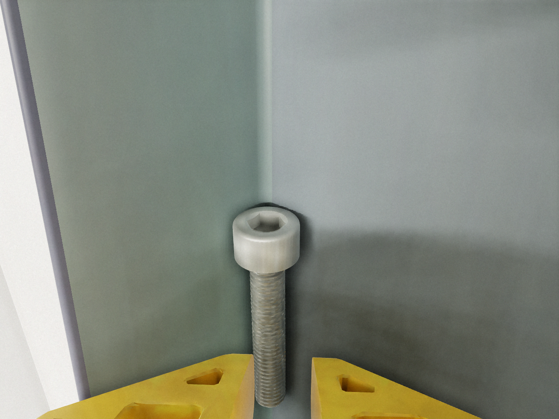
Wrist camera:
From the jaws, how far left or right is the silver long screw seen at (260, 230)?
0.4 centimeters to the left

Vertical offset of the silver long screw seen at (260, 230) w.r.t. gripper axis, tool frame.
2.3 centimeters up

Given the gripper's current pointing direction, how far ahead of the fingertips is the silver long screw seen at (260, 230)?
1.5 centimeters

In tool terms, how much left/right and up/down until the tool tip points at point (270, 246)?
0.2 centimeters to the left, 2.4 centimeters up

